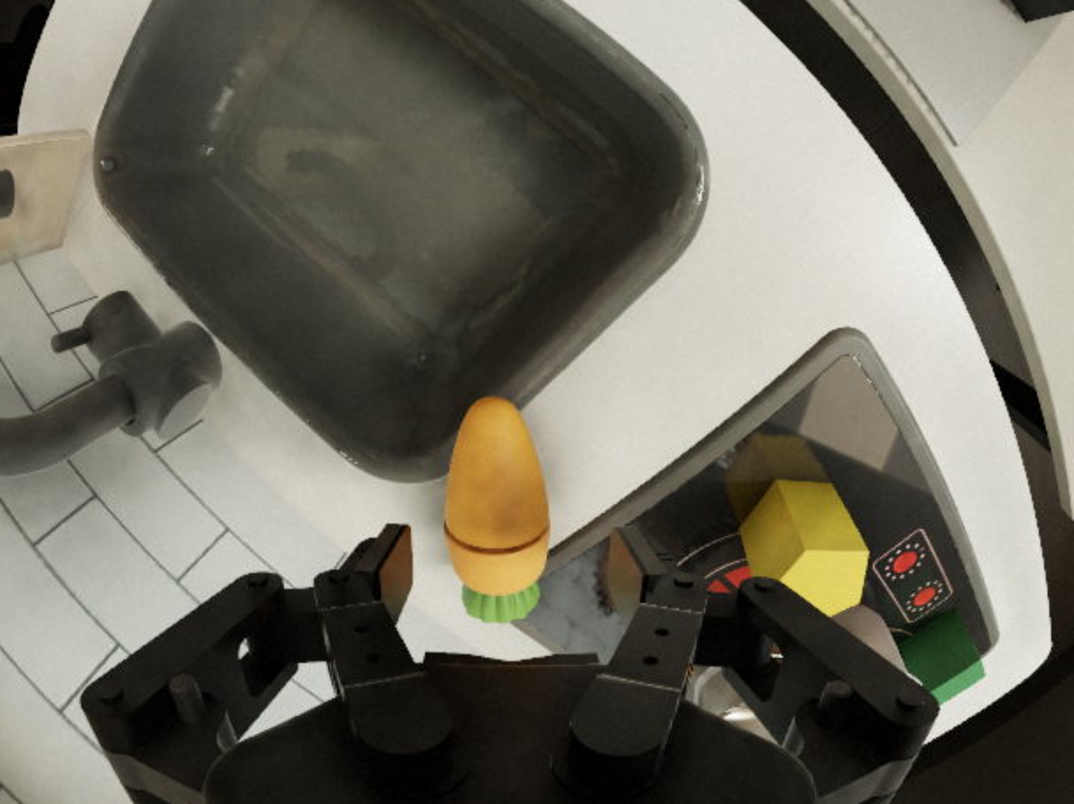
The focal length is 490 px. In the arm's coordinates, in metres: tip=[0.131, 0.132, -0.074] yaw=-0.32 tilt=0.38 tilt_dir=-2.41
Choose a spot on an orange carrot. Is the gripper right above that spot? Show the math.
Orange carrot: at (489, 494)
Where the gripper would land: (516, 539)
Offset right in the image ~ -0.009 m
Offset up in the image ~ 0.017 m
Image right, in the arm's axes = (cos(yaw), sin(yaw)) = (cos(-0.32), sin(-0.32)) = (0.949, -0.315)
Image up, in the arm's axes = (-sin(yaw), cos(yaw)) = (0.315, 0.949)
Move = offset right * image right + offset up * image up = -0.009 * (0.949, -0.315) + 0.017 * (0.315, 0.949) = (-0.003, 0.019) m
New position = tip + move = (0.131, 0.132) + (-0.003, 0.019) = (0.128, 0.151) m
Distance to move = sqrt((-0.003)**2 + 0.019**2) = 0.019 m
Lined up (within 0.02 m)? 0.019 < 0.02, so yes
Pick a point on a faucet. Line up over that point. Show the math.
Faucet: at (166, 369)
Where the gripper would land: (516, 539)
Offset right in the image ~ -0.143 m
Offset up in the image ~ 0.046 m
Image right, in the arm's axes = (cos(yaw), sin(yaw)) = (cos(-0.32), sin(-0.32)) = (0.949, -0.315)
Image up, in the arm's axes = (-sin(yaw), cos(yaw)) = (0.315, 0.949)
Move = offset right * image right + offset up * image up = -0.143 * (0.949, -0.315) + 0.046 * (0.315, 0.949) = (-0.121, 0.089) m
New position = tip + move = (0.131, 0.132) + (-0.121, 0.089) = (0.010, 0.221) m
Distance to move = sqrt((-0.121)**2 + 0.089**2) = 0.150 m
Lined up before moving (within 0.02 m)? 0.150 >= 0.02, so no
